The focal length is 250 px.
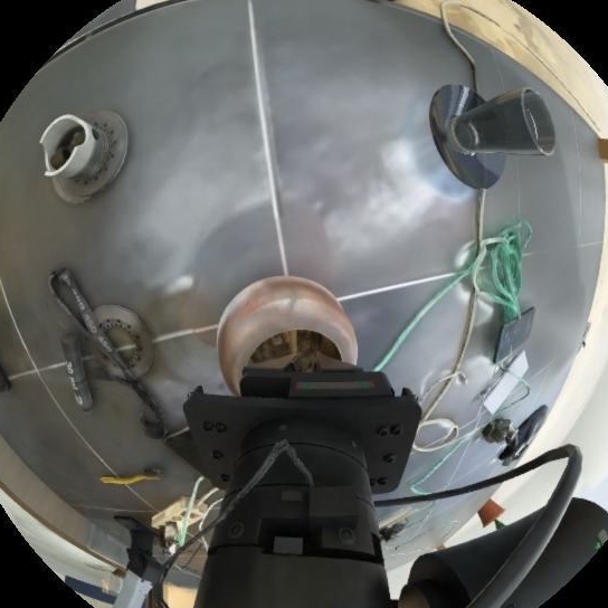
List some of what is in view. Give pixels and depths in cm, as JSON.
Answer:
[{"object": "drinking glass", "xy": [509, 132], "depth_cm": 14.7}, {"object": "dark saucer", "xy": [445, 101], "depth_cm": 21.0}, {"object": "tangled green cord", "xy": [516, 278], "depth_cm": 33.6}, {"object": "flat ring disc", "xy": [106, 121], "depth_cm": 15.7}]

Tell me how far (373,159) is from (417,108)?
10.2 centimetres

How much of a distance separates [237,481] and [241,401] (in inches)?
1.32

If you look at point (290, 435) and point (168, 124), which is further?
point (168, 124)

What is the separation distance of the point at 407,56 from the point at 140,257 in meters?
0.398

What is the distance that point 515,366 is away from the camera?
1.471ft

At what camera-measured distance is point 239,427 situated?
96 mm

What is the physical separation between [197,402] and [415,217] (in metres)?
0.291

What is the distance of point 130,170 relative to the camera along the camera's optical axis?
18.9 cm

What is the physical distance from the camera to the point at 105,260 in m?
0.212

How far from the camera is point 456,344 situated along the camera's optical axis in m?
0.365

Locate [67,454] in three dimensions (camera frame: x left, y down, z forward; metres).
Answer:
(0.461, 0.279, 0.274)

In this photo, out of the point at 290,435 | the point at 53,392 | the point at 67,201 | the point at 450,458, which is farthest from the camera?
the point at 450,458

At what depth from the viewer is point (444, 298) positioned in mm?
325

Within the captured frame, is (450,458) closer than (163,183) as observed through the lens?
No

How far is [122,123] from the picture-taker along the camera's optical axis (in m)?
0.164

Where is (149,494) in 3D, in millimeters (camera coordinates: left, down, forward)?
(321, 378, 344)

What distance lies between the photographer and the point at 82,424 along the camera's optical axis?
26.4 cm
